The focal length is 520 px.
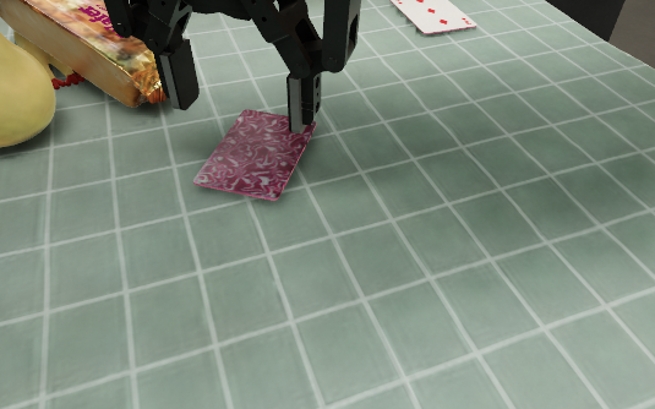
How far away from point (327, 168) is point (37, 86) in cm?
19.5

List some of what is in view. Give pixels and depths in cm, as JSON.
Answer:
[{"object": "playing card", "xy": [420, 12], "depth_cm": 50.8}]

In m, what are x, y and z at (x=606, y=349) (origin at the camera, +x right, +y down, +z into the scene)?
(0.133, 0.069, 0.244)

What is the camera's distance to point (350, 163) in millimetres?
345

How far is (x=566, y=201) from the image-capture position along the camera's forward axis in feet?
1.04

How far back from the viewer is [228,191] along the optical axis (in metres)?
0.33

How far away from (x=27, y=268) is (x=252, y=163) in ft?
0.46

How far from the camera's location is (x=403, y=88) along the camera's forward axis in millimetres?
413

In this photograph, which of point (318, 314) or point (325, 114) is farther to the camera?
point (325, 114)

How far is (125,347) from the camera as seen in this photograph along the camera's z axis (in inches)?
9.68

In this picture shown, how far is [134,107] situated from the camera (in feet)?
1.26

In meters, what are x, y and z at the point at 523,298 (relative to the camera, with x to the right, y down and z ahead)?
(0.101, 0.048, 0.265)

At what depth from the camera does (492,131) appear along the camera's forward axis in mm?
369

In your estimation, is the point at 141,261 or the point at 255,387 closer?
the point at 255,387

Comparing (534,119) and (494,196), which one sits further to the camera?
(534,119)

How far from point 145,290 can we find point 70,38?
0.677 ft

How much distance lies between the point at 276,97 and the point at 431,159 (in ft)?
0.45

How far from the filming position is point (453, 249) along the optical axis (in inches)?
11.39
